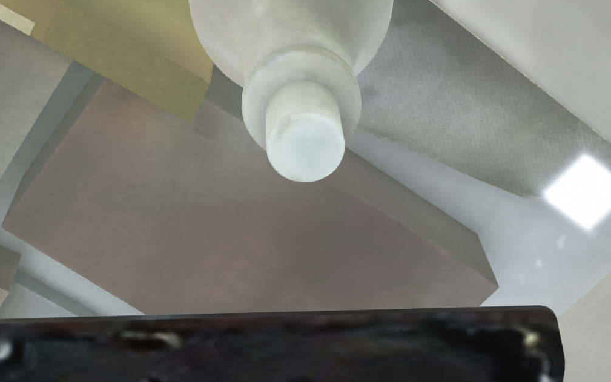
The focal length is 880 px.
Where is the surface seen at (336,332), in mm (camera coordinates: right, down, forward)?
(4, 16, 99)

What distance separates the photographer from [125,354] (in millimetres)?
99

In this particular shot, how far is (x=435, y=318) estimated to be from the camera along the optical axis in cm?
9.8

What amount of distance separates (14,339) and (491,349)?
5.4 cm

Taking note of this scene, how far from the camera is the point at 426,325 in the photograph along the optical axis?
99 mm

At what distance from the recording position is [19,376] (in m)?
0.10

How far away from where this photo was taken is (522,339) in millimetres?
101

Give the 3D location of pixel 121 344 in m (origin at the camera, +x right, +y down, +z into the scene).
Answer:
(-0.021, 0.017, 0.098)

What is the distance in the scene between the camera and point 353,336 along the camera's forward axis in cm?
9.9

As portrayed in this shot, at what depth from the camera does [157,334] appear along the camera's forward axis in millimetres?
98

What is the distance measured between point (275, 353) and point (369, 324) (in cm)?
1.1

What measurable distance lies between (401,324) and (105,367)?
3.4 cm

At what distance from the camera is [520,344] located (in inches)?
3.97

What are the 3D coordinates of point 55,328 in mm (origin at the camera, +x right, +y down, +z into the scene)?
(-28, 15, 97)

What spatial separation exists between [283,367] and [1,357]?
32 millimetres

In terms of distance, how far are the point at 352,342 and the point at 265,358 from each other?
0.01 metres

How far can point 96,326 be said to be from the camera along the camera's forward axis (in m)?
0.10
